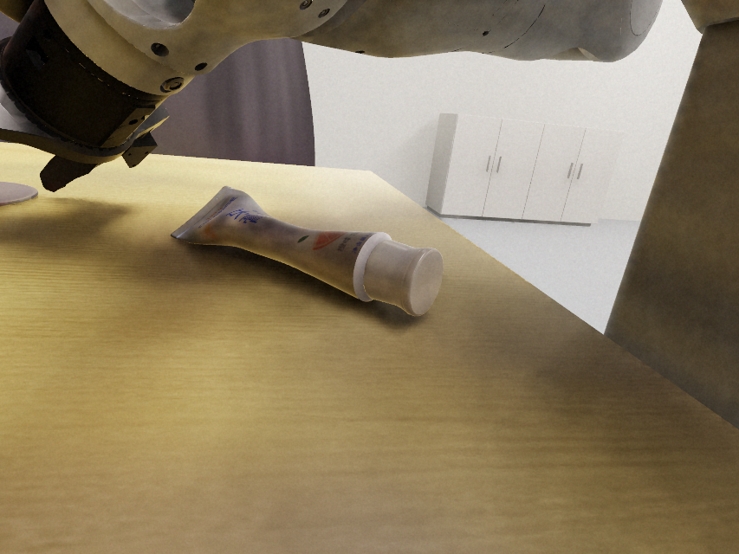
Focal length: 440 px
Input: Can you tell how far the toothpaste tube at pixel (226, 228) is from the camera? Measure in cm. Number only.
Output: 23.6
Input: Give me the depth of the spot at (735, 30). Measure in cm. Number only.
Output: 21.3
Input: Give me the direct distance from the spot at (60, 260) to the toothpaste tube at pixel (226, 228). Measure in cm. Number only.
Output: 8.5
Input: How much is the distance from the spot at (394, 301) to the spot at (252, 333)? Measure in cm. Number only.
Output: 6.3
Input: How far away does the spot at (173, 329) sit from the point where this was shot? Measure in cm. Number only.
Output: 16.7
